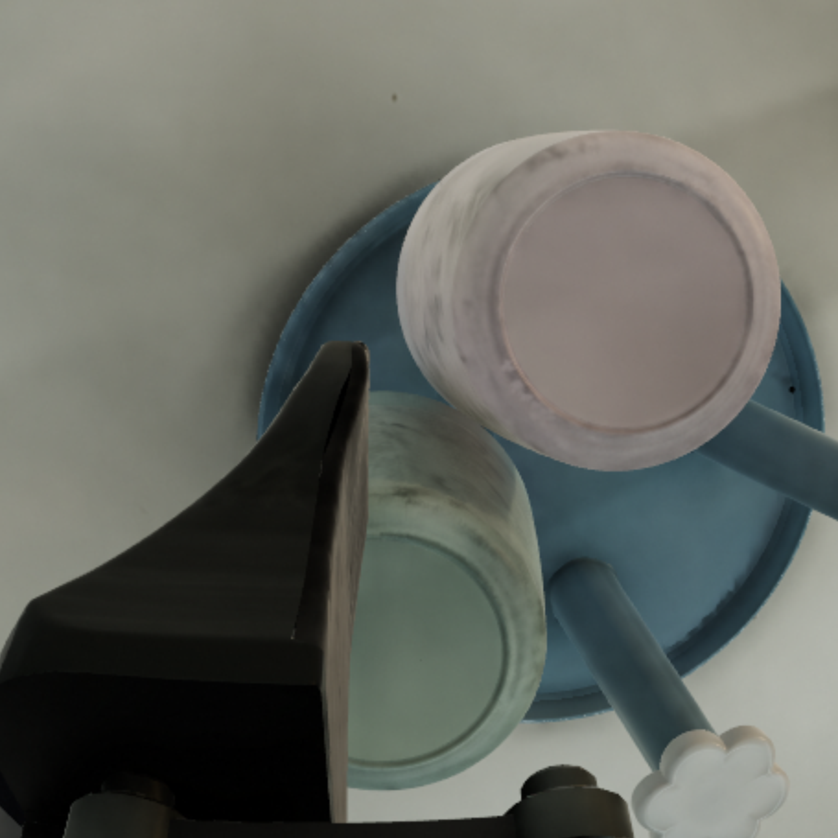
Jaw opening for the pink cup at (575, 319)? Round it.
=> Around 6 cm
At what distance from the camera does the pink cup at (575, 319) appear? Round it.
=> Around 14 cm
